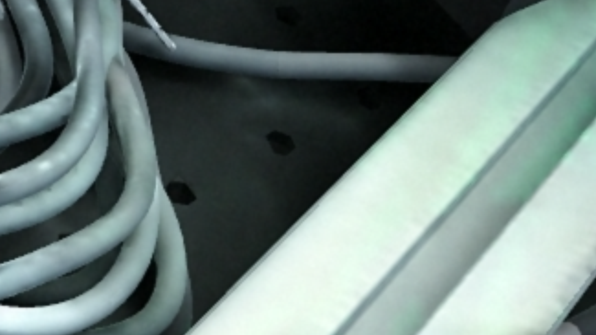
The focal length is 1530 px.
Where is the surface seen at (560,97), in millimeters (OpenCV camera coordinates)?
(48, -13, 284)

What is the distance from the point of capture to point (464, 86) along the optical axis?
259 millimetres

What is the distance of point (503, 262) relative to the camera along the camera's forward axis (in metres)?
0.24

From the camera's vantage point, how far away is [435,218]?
0.779 feet

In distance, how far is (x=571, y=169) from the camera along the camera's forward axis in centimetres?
25.4

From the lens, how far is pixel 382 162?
0.24 meters

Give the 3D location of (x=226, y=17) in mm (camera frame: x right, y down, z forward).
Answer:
(-14, -30, 309)

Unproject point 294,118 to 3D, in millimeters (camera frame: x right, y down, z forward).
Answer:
(-1, -10, 297)

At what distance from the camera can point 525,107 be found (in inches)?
10.24

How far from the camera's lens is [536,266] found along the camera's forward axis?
237mm

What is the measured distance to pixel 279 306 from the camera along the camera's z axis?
21.7cm

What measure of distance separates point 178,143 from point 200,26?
3.2 centimetres

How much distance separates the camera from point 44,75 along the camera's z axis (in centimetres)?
25.6
